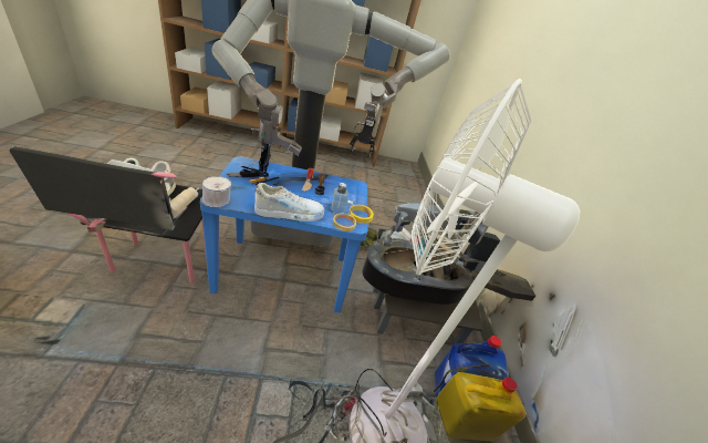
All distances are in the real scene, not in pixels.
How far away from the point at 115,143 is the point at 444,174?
8.937ft

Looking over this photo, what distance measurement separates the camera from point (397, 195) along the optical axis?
2.605 m

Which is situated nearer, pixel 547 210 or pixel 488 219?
pixel 547 210

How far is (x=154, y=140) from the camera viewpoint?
250.7cm

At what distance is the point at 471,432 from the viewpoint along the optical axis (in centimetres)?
112.5

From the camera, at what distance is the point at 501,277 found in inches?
52.03

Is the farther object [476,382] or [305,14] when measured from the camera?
[305,14]

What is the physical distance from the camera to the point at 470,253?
127.4 centimetres

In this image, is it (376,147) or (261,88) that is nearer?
(261,88)

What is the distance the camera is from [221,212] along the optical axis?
3.758ft

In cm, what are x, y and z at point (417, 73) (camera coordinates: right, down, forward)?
(27.3, -63.3, 130.8)

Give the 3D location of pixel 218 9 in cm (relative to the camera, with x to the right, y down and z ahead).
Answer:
(-98.6, -154.2, 222.1)

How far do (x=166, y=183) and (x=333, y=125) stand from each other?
1.714 m

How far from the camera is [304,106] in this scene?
4.814ft

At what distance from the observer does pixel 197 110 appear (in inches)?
104.55

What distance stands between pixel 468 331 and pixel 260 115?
129.7cm

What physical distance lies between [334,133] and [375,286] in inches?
72.85

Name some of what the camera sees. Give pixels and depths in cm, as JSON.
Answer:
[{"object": "cream roll", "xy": [183, 196], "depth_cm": 134.7}, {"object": "yellow jug", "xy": [490, 414], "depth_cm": 103.5}, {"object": "white sneaker", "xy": [305, 210], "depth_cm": 115.2}]
